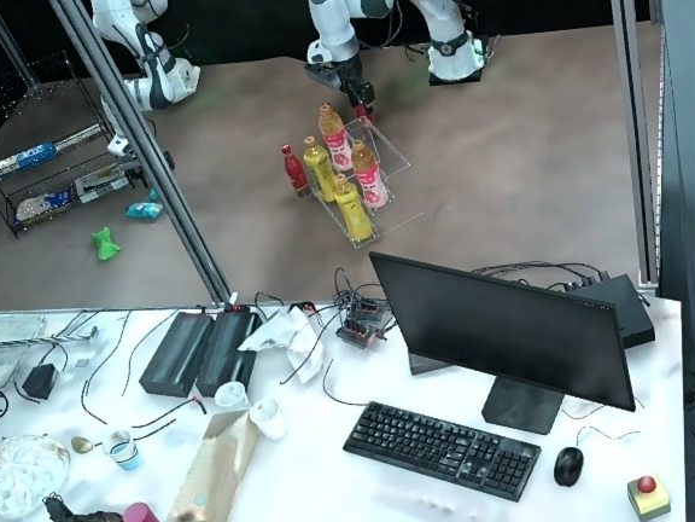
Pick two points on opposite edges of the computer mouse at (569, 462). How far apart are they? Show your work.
Physical size ≈ 9.1 cm
Endpoints: (563, 486), (573, 447)
Size in the image = √((573 - 563)² + (486 - 447)²) = 40 px
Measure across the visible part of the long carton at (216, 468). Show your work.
Physical size ≈ 12.4 cm
Endpoints: (193, 458), (242, 480)
Size in the image = √((242 - 193)² + (480 - 458)²) = 54 px
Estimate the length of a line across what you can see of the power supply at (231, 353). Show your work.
Physical size ≈ 13.2 cm
Endpoints: (207, 345), (255, 361)
Size in the image = √((255 - 207)² + (361 - 345)²) = 51 px
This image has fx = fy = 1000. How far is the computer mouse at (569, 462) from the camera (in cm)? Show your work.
Depth = focal length · physical size / size in the image = 1000 · 9.1 / 40 = 227.5 cm
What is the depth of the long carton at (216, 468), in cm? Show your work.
Depth = focal length · physical size / size in the image = 1000 · 12.4 / 54 = 229.6 cm
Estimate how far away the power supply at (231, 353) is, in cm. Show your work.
Depth = focal length · physical size / size in the image = 1000 · 13.2 / 51 = 258.8 cm
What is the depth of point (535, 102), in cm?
310.6
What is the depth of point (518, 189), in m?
2.835
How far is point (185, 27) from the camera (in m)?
3.574
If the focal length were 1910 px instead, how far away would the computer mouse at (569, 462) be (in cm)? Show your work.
Depth = focal length · physical size / size in the image = 1910 · 9.1 / 40 = 434.5 cm
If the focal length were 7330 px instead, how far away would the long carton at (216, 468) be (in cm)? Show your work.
Depth = focal length · physical size / size in the image = 7330 · 12.4 / 54 = 1683.2 cm
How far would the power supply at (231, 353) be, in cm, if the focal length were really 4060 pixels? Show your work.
Depth = focal length · physical size / size in the image = 4060 · 13.2 / 51 = 1050.8 cm
